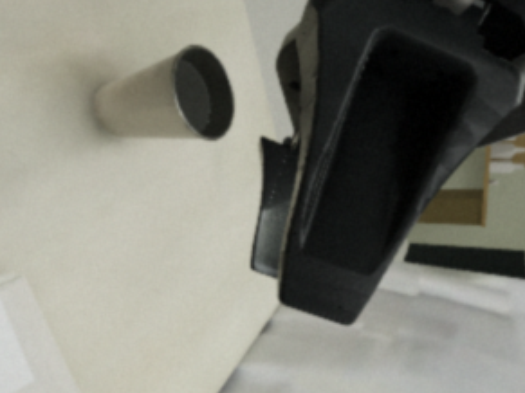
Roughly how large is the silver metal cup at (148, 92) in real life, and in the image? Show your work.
True size: about 15.4 cm
Endpoints: (97, 92), (234, 92)
Size in pixels = 234 - 97 = 137 px
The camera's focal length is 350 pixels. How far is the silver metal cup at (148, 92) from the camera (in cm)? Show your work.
Depth = focal length * true size / size in pixels = 350 * 15.4 / 137 = 39.3 cm
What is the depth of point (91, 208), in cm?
40.6
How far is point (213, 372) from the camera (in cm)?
61.2
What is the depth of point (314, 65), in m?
0.079
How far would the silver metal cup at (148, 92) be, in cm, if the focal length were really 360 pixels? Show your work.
Depth = focal length * true size / size in pixels = 360 * 15.4 / 137 = 40.5 cm
